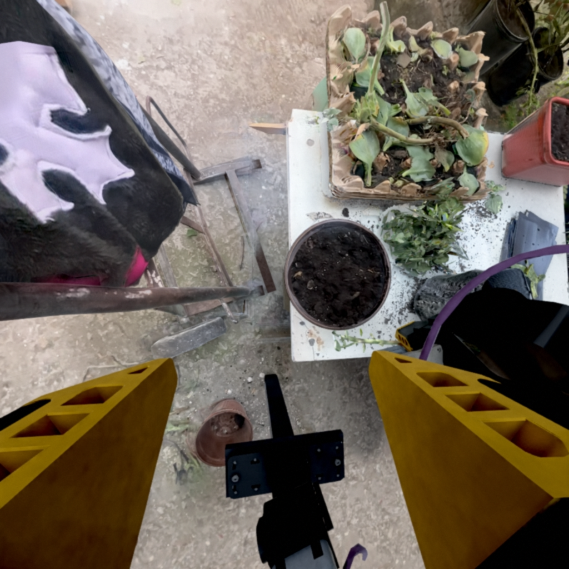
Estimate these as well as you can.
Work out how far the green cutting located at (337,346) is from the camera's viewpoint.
Roughly 34.5 cm from the viewpoint.
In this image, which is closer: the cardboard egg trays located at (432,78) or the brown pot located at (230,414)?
Closer: the cardboard egg trays
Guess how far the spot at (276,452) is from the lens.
About 36.2 cm from the camera.
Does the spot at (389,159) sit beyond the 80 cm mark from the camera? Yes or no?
no
